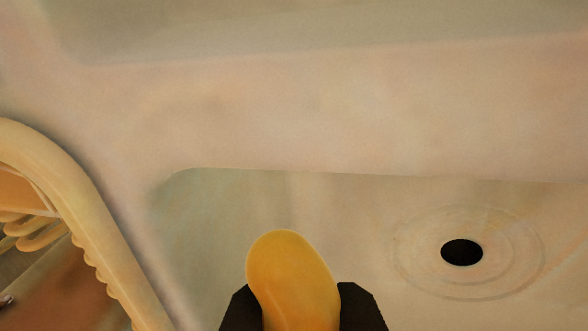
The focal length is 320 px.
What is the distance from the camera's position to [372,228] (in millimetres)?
147

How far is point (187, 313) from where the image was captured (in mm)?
117

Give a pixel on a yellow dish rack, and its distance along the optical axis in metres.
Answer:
[51, 171], 0.076 metres

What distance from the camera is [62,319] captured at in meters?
0.125

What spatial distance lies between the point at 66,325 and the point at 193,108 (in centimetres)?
11.7

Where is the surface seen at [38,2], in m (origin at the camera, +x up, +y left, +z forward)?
(0.031, 0.048, 0.061)

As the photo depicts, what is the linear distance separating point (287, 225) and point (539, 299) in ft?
0.393

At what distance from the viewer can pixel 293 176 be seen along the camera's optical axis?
0.465 ft

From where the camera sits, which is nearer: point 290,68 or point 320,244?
point 290,68

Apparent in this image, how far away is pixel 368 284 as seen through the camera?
0.556 feet

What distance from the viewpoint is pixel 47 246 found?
0.643 ft

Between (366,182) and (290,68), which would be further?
(366,182)

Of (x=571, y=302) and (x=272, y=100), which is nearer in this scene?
(x=272, y=100)

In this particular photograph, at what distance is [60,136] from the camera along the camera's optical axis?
0.079m

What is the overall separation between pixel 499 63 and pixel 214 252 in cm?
11.1

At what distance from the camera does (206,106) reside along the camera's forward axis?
2.48 inches

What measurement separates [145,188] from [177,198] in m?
0.019

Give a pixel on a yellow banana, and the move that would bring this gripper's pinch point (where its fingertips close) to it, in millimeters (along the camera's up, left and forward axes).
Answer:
(312, 291), offset (12, -3, -25)

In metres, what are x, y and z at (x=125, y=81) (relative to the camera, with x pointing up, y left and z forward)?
(0.017, 0.034, 0.065)
